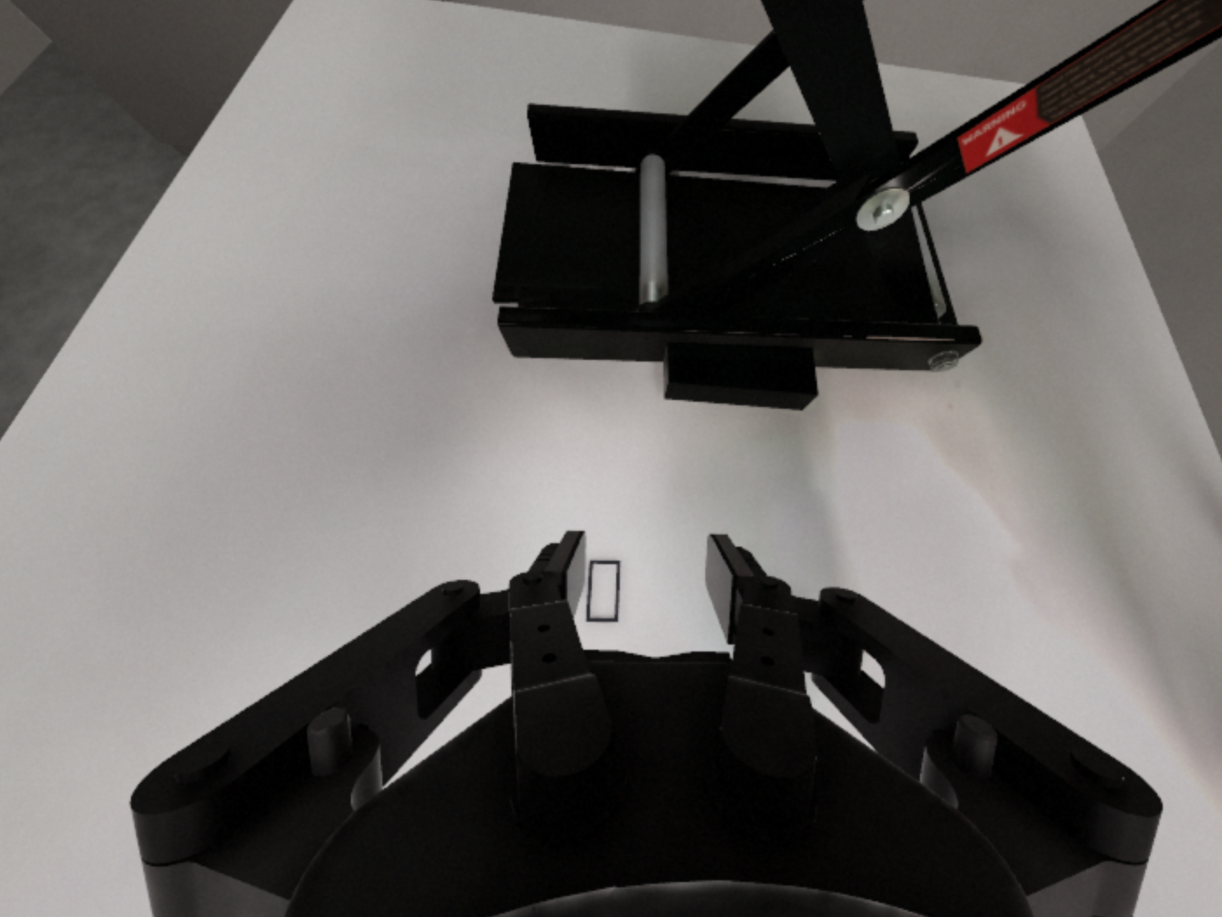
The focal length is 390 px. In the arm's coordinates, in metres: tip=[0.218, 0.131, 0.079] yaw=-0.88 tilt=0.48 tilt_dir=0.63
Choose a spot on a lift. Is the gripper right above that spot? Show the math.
Lift: pixel (611, 234)
Where the gripper would land: (634, 570)
Offset right in the image ≈ -0.029 m
Offset up in the image ≈ 0.294 m
Image right, in the arm's axes = (cos(yaw), sin(yaw)) = (cos(-0.88), sin(-0.88)) = (0.637, -0.771)
Image up, in the arm's axes = (-sin(yaw), cos(yaw)) = (0.771, 0.637)
Move = offset right * image right + offset up * image up = -0.029 * (0.637, -0.771) + 0.294 * (0.771, 0.637) = (0.208, 0.210) m
Target = tip + move = (0.218, 0.131) + (0.208, 0.210) = (0.426, 0.341) m
Distance to move = sqrt(0.208^2 + 0.210^2) = 0.296 m
Lined up (within 0.02 m)? 0.296 >= 0.02, so no
